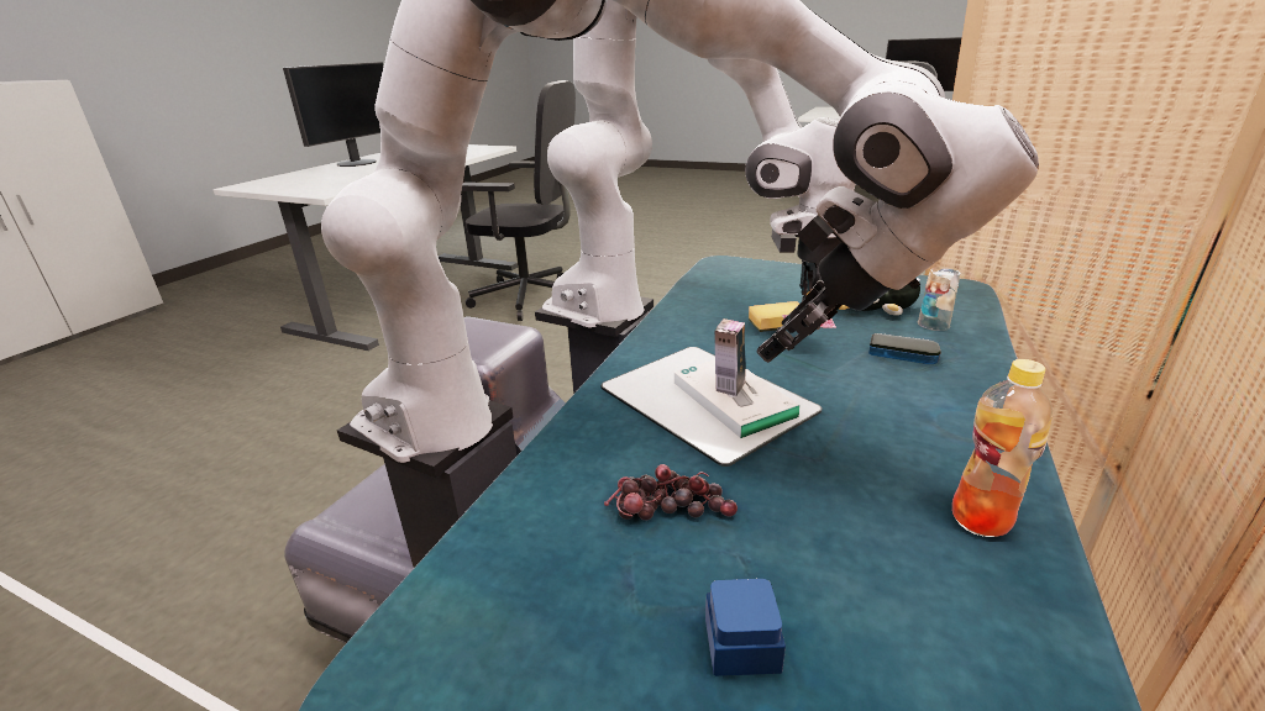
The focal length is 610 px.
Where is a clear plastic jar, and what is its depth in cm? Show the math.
Position in the image: (943, 296)
Edges: (932, 330), (945, 268)
Apparent size = sqrt((945 - 932)^2 + (330 - 268)^2) = 63 px
Actual size ≈ 12.5 cm
Distance = focal length * actual size / apparent size = 610 * 12.5 / 63 = 121.0 cm
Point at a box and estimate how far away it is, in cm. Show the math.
Position in the image: (729, 354)
Edges: (729, 319), (731, 394)
Apparent size = sqrt((731 - 729)^2 + (394 - 319)^2) = 75 px
Actual size ≈ 11.8 cm
Distance = focal length * actual size / apparent size = 610 * 11.8 / 75 = 96.0 cm
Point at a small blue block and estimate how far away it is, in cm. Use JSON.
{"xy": [749, 628], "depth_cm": 54.4}
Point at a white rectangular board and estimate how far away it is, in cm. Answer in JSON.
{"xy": [656, 389], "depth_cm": 102.7}
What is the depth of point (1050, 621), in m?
0.607
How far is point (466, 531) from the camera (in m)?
0.748
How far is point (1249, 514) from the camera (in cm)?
91.5
